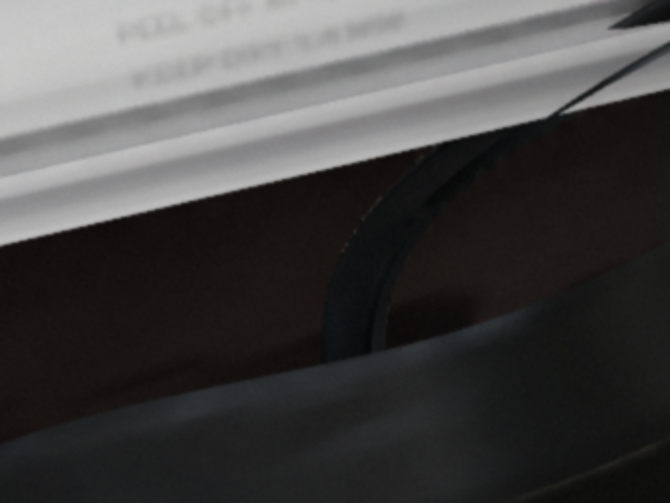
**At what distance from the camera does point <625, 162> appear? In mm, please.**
It's 364 mm away.

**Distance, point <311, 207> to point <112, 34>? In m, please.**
I get 0.093 m.

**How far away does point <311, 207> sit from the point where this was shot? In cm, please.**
About 34.7 cm.

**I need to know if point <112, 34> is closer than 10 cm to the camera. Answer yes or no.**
No.

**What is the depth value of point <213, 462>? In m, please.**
Roughly 0.277 m from the viewpoint.

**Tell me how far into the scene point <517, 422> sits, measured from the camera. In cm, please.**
That's 27.0 cm.

